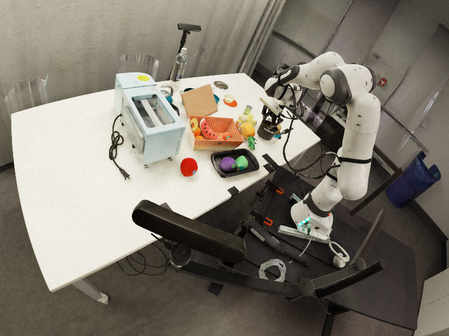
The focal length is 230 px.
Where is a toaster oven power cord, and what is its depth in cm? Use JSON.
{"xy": [125, 174], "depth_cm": 85.3}
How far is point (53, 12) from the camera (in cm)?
86.0
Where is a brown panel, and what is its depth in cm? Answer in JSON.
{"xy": [198, 100], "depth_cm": 129.5}
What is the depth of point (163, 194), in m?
0.885
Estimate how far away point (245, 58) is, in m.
2.850
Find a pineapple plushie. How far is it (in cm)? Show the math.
Location: (245, 133)
Endpoints: (245, 122), (252, 149)
Apparent span = √((252 - 245)² + (149 - 122)²) = 28 px
Real span ≈ 16.4 cm
Depth = focal length · real span / apparent span = 230 · 16.4 / 28 = 134.7 cm
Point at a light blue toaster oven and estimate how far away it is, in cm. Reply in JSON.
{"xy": [158, 138], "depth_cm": 85.3}
